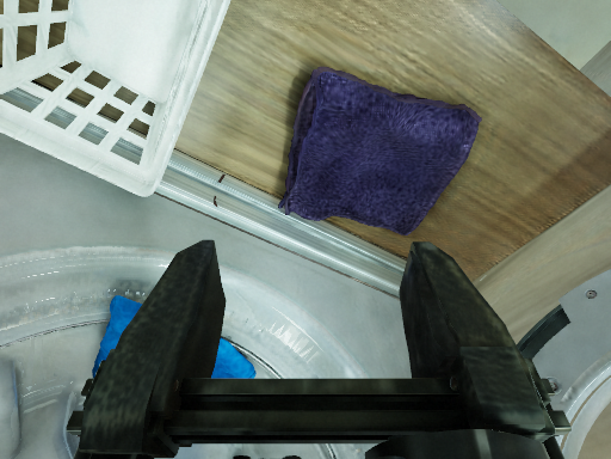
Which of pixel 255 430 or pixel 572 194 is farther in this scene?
pixel 572 194

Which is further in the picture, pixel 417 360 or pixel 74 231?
pixel 74 231

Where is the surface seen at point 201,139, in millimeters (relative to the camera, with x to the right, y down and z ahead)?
(-72, -62, 244)

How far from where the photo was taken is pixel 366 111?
21.3 cm

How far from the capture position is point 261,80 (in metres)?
0.215

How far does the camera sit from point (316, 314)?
8.96 inches

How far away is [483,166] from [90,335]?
0.883ft

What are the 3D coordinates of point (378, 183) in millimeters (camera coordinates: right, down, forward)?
(52, -33, 251)

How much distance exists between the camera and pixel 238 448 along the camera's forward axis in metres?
0.263

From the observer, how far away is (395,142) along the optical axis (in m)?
0.228

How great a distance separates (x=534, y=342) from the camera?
189 millimetres

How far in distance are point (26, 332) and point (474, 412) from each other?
0.196 metres

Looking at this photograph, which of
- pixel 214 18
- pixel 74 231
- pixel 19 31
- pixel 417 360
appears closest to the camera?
pixel 417 360

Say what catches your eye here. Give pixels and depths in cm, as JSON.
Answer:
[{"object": "purple cloth", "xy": [362, 170], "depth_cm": 24.2}, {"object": "white plastic basket", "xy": [159, 63], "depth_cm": 21.1}]

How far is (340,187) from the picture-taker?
0.249 meters

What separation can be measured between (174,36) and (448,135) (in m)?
0.172

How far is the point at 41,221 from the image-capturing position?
177mm

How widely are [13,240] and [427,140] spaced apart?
9.05 inches
